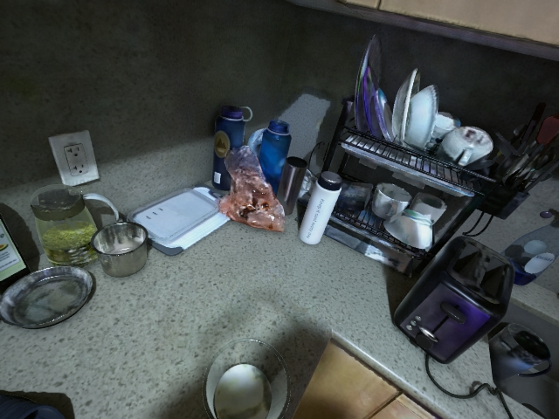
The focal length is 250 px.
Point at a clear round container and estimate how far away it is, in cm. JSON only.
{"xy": [236, 373], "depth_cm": 44.1}
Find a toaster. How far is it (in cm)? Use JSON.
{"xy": [485, 286], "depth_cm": 58.7}
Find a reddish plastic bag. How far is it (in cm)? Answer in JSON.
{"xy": [253, 210], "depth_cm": 77.3}
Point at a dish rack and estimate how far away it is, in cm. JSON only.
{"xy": [469, 208], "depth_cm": 61.6}
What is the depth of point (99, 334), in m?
0.46
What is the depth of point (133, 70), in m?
0.55
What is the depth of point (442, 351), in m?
0.53
